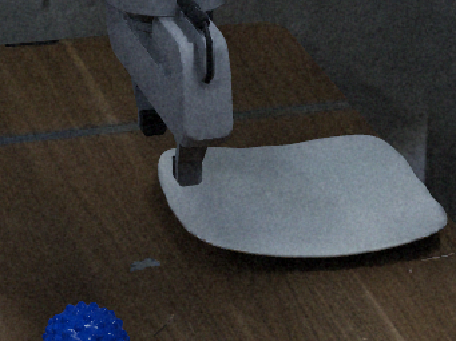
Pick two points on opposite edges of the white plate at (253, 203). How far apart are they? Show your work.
Real size ≈ 21.6 cm
Opposite edges: (170, 209), (427, 189)
Size in the image = √((427 - 170)² + (209 - 189)²) = 258 px
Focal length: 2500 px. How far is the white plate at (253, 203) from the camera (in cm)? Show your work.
Distance = focal length × real size / size in the image = 2500 × 21.6 / 258 = 209.3 cm
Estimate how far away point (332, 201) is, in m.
2.052
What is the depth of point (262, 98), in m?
2.275
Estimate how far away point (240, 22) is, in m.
2.455
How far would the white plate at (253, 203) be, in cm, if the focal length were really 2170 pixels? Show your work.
Distance = focal length × real size / size in the image = 2170 × 21.6 / 258 = 181.7 cm
